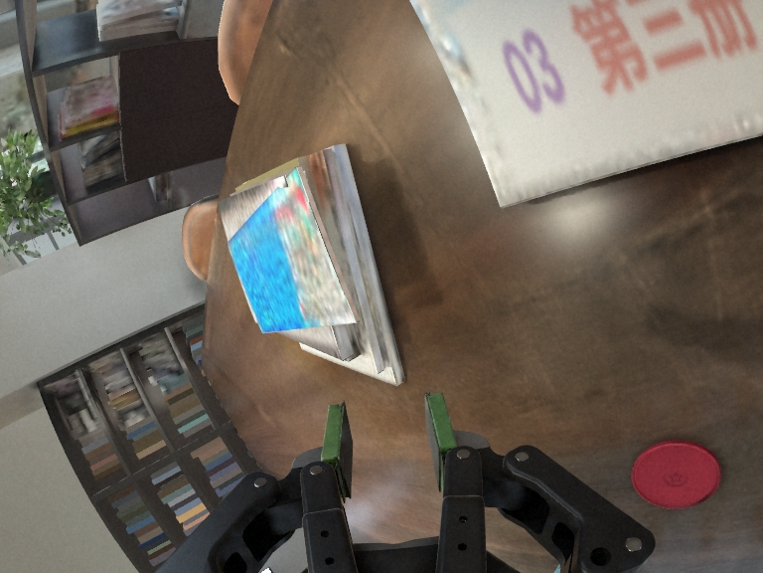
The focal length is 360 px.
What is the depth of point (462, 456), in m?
0.106
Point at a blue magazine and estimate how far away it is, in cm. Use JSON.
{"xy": [279, 244], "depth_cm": 37.8}
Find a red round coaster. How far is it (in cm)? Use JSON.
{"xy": [687, 484], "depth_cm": 20.2}
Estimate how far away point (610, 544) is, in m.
0.062
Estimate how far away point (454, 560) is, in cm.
6.6
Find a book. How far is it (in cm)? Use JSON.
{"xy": [340, 245], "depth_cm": 38.2}
